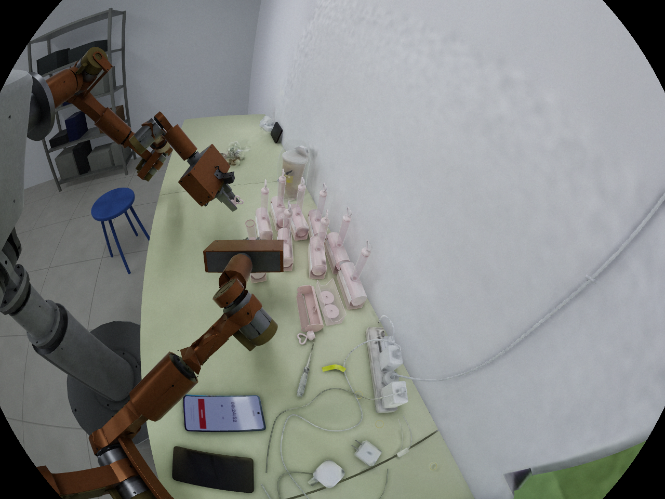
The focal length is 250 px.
Q1. Which of the pink cylinder at [262, 220] or the phone at [221, 413] is the shorter distance from the camera?
A1. The phone

Q2. Compute the depth of the clear pink shell at [333, 289] in camera coordinates. I need it in mm.
A2. 658 millimeters

Q3. How far away does the spot at pixel [270, 233] sit from the point where this was shot? I need it in mm.
A3. 716 millimeters

Q4. What is the depth value of the spot at pixel [260, 310]? I need it in mm.
A4. 339 millimeters

Q5. Compute the depth of the spot at pixel [205, 422] in camera coordinates. I need it in mm.
A5. 371 millimeters

Q6. distance camera the spot at pixel [250, 268]
I need it in mm.
A6. 414 millimeters

Q7. Roughly how far is the phone at [221, 413] from the clear pink shell at [333, 289] in the actual scene? I need it in mm.
A7. 407 millimeters

Q8. For this image, determine the depth of the spot at pixel [194, 349]. I need it in mm.
A8. 301 millimeters

